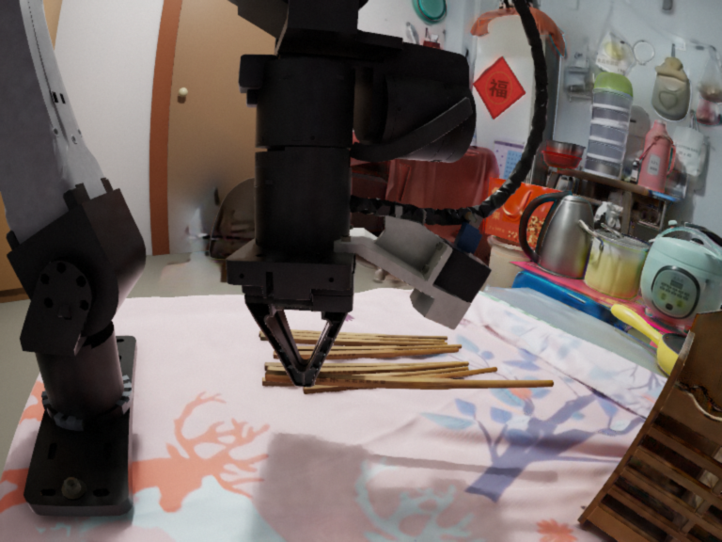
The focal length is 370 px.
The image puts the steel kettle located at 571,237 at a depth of 87.8 cm.
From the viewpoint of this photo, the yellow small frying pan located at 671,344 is 45.5 cm away.
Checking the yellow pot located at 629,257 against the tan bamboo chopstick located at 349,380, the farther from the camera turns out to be the yellow pot.
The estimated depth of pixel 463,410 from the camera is 31.4 cm.
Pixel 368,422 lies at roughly 28.3 cm from the camera.
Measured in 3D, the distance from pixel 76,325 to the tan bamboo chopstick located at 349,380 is 17.6 cm.
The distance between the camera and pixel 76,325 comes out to 15.9 cm.
